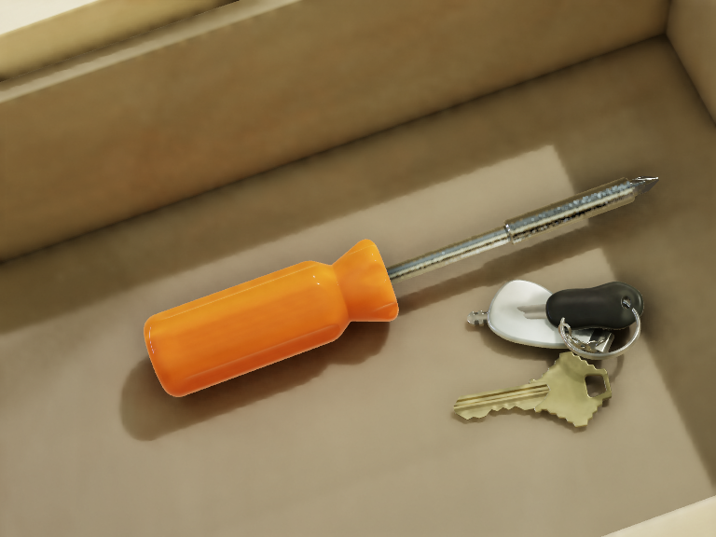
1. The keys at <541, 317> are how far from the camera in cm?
45.0 cm
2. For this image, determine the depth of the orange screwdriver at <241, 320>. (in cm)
43.9 cm
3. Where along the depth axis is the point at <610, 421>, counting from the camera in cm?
43.7 cm
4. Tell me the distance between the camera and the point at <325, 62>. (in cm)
45.0 cm
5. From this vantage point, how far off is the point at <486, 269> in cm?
46.8 cm
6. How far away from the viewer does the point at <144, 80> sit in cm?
42.7 cm
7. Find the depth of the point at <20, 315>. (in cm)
48.3 cm
